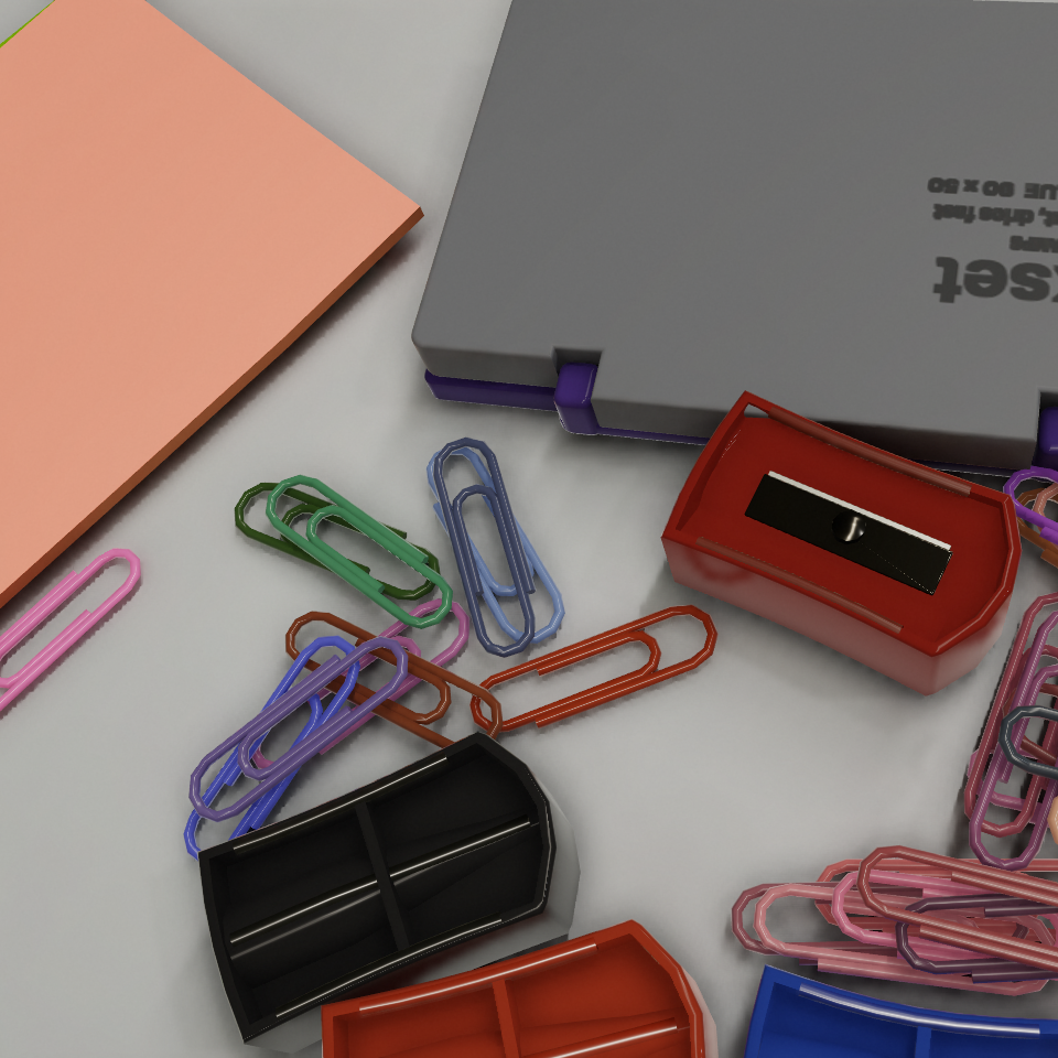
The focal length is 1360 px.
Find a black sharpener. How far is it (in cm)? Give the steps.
Pixel: (322, 880)
Edge pixels: (217, 964), (564, 815)
Apparent span = √((564 - 217)² + (964 - 815)²) = 378 px
True span ≈ 3.7 cm
Distance from the camera = focal length · true span / apparent span = 1360 · 3.7 / 378 = 13.3 cm
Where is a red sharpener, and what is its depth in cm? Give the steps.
Pixel: (889, 591)
Edge pixels: (691, 469), (1007, 613)
Apparent span = √((1007 - 691)² + (613 - 469)²) = 347 px
True span ≈ 3.7 cm
Distance from the camera = focal length · true span / apparent span = 1360 · 3.7 / 347 = 14.5 cm
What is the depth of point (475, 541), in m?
0.166
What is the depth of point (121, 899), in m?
0.153
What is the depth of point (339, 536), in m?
0.169
